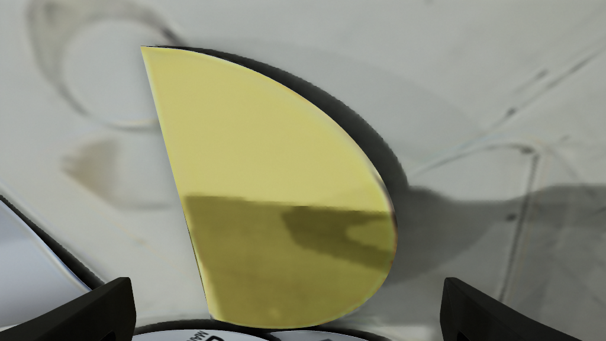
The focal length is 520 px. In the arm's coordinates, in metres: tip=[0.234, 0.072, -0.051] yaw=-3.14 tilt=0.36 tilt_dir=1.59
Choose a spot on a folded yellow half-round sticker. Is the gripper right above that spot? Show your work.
Folded yellow half-round sticker: pixel (324, 242)
Going straight down, the gripper lands at: (289, 220)
Offset right in the image ≈ 0.010 m
Offset up in the image ≈ -0.006 m
Image right, in the arm's axes = (cos(yaw), sin(yaw)) = (cos(-3.14), sin(-3.14)) = (-1.000, -0.002)
Image up, in the arm's axes = (-sin(yaw), cos(yaw)) = (0.002, -1.000)
Move = offset right × image right + offset up × image up = 0.010 × (-1.000, -0.002) + (-0.006) × (0.002, -1.000) = (-0.010, 0.006) m
Target = tip + move = (0.234, 0.072) + (-0.010, 0.006) = (0.224, 0.078) m
Length of the move = √((-0.010)² + 0.006²) = 0.012 m
Lined up (within 0.02 m)? 0.012 < 0.02, so yes
